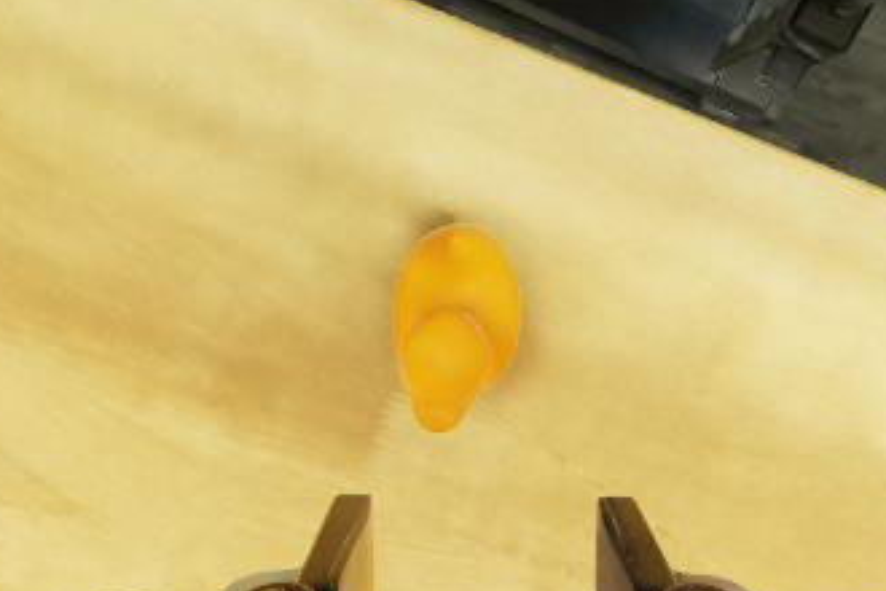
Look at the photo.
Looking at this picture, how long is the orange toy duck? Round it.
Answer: 5 centimeters.
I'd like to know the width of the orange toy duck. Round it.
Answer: 4 centimeters.
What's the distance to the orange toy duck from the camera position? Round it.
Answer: 22 centimeters.
